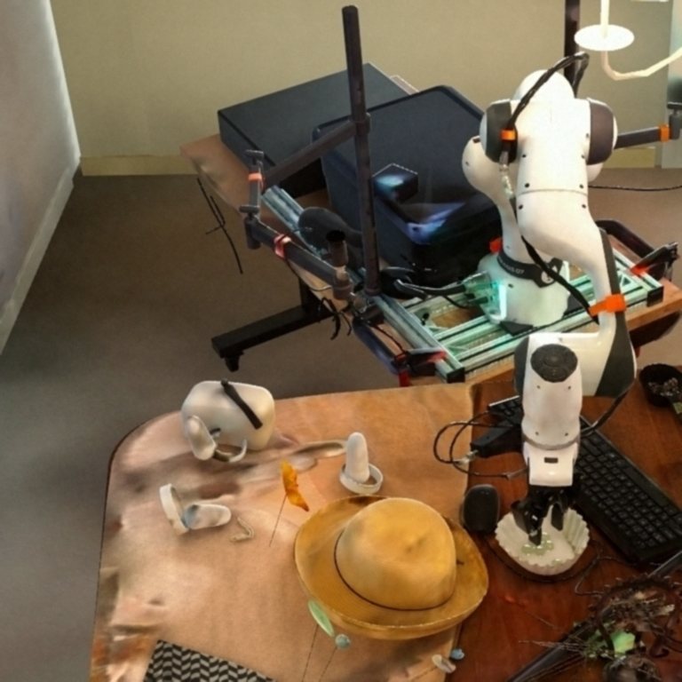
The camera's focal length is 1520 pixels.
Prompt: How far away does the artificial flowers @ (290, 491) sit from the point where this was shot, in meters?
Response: 2.33 m

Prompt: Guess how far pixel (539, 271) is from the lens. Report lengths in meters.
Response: 2.87 m

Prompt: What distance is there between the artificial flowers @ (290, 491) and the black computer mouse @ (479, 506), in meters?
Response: 0.36 m

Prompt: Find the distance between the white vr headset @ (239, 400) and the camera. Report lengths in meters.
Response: 2.66 m

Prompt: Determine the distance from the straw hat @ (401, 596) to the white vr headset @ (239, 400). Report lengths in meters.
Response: 0.53 m

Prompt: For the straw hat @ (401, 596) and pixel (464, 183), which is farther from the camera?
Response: pixel (464, 183)

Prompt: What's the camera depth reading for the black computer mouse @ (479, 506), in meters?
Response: 2.52 m

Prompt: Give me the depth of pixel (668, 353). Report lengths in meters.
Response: 4.10 m

